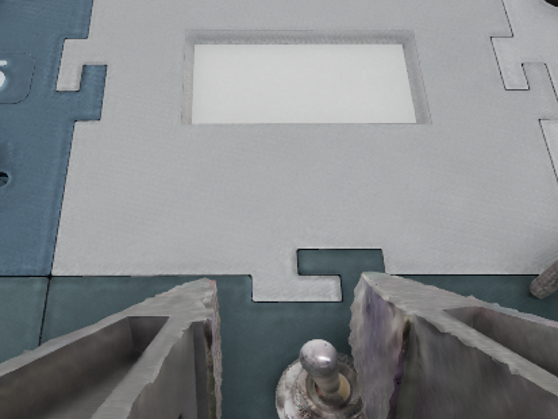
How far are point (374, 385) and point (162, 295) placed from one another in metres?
0.027

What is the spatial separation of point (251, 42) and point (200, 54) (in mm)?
13

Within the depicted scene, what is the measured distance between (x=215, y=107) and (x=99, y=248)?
42 mm

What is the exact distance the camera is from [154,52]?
0.138 m

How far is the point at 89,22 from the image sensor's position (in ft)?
0.468

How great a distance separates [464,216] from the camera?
119 millimetres

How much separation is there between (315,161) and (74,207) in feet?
0.163

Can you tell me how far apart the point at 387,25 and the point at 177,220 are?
0.072 metres

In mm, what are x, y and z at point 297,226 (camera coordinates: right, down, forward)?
(3, 3, 115)

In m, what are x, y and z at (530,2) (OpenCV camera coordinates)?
(0.060, -0.050, 0.155)

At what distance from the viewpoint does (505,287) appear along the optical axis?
11.1 cm

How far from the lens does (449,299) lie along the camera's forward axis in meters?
0.064

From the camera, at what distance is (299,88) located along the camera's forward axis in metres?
0.137

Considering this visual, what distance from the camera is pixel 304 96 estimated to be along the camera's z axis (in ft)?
0.445

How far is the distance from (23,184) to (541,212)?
0.103m

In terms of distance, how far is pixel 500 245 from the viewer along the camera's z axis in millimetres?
116

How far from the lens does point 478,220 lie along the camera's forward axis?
0.389ft

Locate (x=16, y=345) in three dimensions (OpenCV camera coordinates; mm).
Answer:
(-46, 24, 98)
